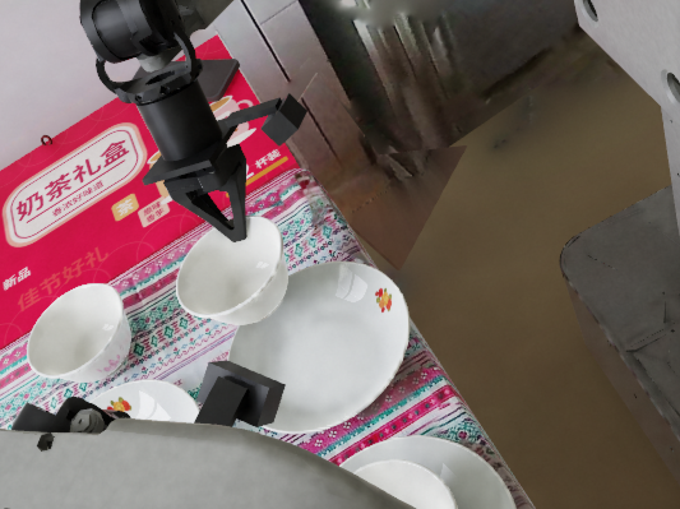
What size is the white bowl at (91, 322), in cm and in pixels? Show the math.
True size ~ 10.5 cm
Opposite edges: (30, 332), (131, 332)
Size in the image = 131 - 30 = 101 px
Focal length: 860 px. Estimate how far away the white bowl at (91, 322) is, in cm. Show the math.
Depth = focal length * true size / size in the image = 860 * 10.5 / 101 = 89.4 cm
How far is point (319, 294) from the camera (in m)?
0.83
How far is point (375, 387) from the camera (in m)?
0.74
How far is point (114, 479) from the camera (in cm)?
31.3
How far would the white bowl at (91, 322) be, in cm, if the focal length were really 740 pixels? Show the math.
Depth = focal length * true size / size in the image = 740 * 10.5 / 101 = 76.9 cm
